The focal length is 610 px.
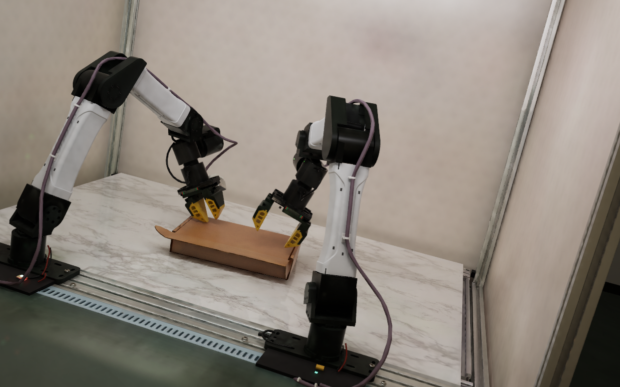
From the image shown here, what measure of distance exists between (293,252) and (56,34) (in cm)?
85.3

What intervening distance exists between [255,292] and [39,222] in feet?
1.47

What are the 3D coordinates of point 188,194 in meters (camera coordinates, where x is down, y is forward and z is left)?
(0.003, 1.451, 0.289)

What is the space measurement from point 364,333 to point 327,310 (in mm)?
188

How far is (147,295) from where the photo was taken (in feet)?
3.91

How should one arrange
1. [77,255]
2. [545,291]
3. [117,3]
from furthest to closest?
[117,3] → [77,255] → [545,291]

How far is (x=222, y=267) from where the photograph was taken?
138.6cm

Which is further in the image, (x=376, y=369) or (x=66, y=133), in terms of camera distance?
(x=66, y=133)

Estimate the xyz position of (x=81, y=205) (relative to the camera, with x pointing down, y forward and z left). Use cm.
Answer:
(3.1, 159.6, 59.8)

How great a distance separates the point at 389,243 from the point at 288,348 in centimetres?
81.9

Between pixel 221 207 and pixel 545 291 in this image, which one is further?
pixel 221 207

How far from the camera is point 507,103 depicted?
1.67 metres

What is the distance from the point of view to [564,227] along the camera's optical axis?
0.93 metres

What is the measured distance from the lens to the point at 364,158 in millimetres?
1060

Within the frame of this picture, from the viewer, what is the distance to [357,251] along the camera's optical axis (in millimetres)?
1678

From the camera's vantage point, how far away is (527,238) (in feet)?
4.05

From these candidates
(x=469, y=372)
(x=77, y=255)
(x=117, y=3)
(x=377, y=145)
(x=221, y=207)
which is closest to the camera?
(x=377, y=145)

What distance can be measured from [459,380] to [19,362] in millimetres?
732

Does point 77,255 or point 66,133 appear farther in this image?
point 77,255

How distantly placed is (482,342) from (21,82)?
1.27 metres

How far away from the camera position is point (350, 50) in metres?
1.74

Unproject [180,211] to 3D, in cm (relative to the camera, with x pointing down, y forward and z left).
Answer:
(5.0, 170.9, 36.2)

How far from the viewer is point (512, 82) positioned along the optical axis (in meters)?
1.65
